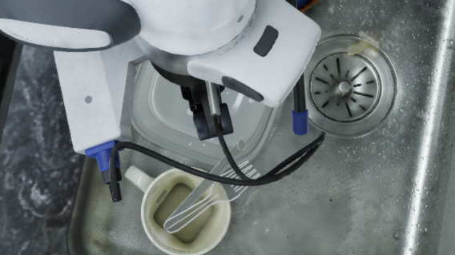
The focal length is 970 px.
> I'm curious how wide the sink drain strainer at x=352, y=95 is.
a. 80 millimetres b. 169 millimetres
a
> i need the depth for the fork at x=184, y=217
a. 690 millimetres b. 1044 millimetres c. 1579 millimetres
b
